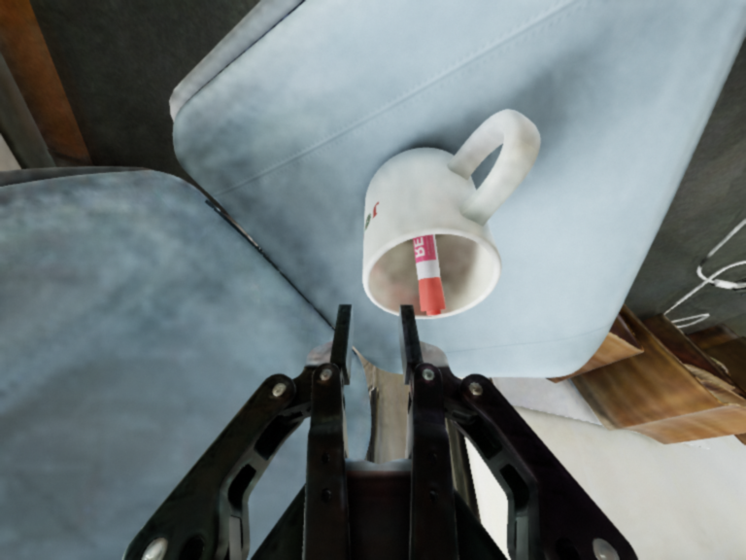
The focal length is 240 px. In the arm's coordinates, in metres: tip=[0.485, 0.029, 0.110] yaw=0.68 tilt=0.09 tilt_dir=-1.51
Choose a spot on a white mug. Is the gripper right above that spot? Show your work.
White mug: pixel (417, 178)
Where the gripper would land: (381, 212)
Gap right in the image ~ 0.024 m
Gap up in the image ~ 0.053 m
Image right, in the arm's axes = (cos(yaw), sin(yaw)) = (cos(0.68), sin(0.68)) = (0.778, 0.629)
Image up, in the arm's axes = (-sin(yaw), cos(yaw)) = (-0.629, 0.778)
Move = gap right * image right + gap up * image up = 0.024 * (0.778, 0.629) + 0.053 * (-0.629, 0.778) = (-0.015, 0.056) m
Target = tip + move = (0.485, 0.029) + (-0.015, 0.056) = (0.470, 0.085) m
Length of the move = sqrt((-0.015)**2 + 0.056**2) = 0.058 m
Lined up (within 0.02 m)? 0.058 >= 0.02, so no
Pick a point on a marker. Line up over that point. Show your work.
Marker: pixel (422, 252)
Where the gripper would land: (381, 212)
Gap right in the image ~ 0.031 m
Gap up in the image ~ 0.007 m (as if seen from straight overhead; perspective puts the point's pixel below the landing spot)
Image right, in the arm's axes = (cos(yaw), sin(yaw)) = (cos(0.68), sin(0.68)) = (0.778, 0.629)
Image up, in the arm's axes = (-sin(yaw), cos(yaw)) = (-0.629, 0.778)
Move = gap right * image right + gap up * image up = 0.031 * (0.778, 0.629) + 0.007 * (-0.629, 0.778) = (0.020, 0.025) m
Target = tip + move = (0.485, 0.029) + (0.020, 0.025) = (0.505, 0.054) m
Length of the move = sqrt(0.020**2 + 0.025**2) = 0.032 m
Lined up already (within 0.02 m)? 0.032 >= 0.02, so no
